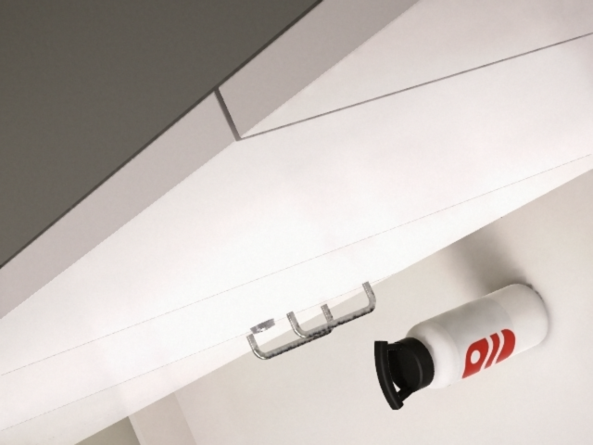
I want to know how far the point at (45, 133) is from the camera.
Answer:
0.61 m
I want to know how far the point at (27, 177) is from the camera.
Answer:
0.64 m
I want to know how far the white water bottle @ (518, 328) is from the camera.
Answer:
2.11 m
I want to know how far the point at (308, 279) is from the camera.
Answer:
1.22 m
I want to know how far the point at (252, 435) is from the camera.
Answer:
2.80 m
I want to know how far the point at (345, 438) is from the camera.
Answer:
2.59 m
